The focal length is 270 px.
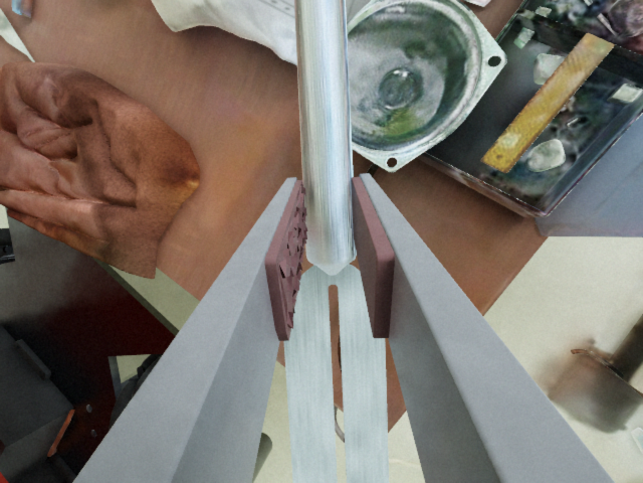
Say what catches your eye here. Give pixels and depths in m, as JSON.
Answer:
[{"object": "yellow-gold strip", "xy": [539, 105], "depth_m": 0.139}, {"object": "brown cloth", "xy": [116, 199], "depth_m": 0.210}]

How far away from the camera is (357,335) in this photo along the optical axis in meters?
0.099

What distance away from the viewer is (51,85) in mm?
222

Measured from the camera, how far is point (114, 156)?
20.9 cm

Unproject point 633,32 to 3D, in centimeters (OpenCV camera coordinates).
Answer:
(15.6, -10.4, 13.3)

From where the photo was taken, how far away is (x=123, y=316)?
272 millimetres

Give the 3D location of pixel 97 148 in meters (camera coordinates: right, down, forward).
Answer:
(-0.181, -0.075, 0.216)

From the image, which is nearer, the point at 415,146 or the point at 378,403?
the point at 378,403

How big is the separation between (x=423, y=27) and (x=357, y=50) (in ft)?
0.115

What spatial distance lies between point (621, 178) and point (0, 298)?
1.933ft

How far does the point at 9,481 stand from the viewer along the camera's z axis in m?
0.285

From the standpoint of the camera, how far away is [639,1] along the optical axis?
13.0 centimetres

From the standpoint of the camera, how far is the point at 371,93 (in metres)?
0.155

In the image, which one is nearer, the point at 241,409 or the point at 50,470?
the point at 241,409

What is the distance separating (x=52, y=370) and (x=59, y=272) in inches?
4.63

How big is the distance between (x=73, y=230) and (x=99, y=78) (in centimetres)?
13.4

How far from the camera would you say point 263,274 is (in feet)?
0.144
